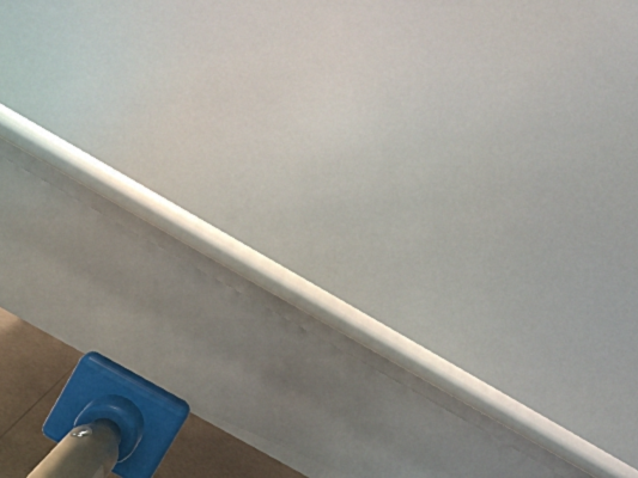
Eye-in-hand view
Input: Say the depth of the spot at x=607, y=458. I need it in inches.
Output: It's about 10.1in away.
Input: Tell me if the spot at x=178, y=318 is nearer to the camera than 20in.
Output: Yes
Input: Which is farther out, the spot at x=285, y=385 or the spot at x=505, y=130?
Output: The spot at x=285, y=385 is the farther one.
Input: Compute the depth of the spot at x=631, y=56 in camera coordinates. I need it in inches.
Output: Close to 9.3in.
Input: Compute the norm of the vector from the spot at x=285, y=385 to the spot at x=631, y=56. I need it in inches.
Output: Somewhere around 7.7in.
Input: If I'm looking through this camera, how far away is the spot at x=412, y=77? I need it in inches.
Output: Roughly 9.4in.
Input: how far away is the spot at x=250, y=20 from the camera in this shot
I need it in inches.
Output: 9.3in, roughly.
